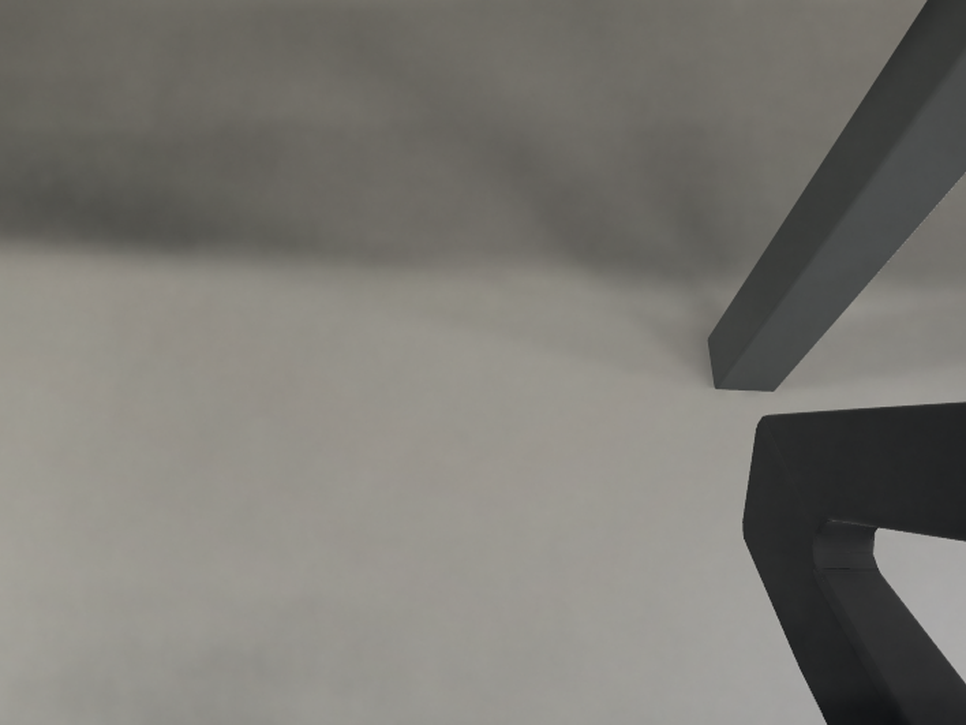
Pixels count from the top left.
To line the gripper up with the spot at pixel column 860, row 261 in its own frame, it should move 250 mm right and 34 mm down.
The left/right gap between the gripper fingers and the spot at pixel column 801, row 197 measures 226 mm right.
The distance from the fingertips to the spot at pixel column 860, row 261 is 431 mm.
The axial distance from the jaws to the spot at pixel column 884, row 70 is 314 mm.
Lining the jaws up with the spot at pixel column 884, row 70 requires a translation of 226 mm right and 56 mm up.
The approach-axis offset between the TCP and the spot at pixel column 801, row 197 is 373 mm.
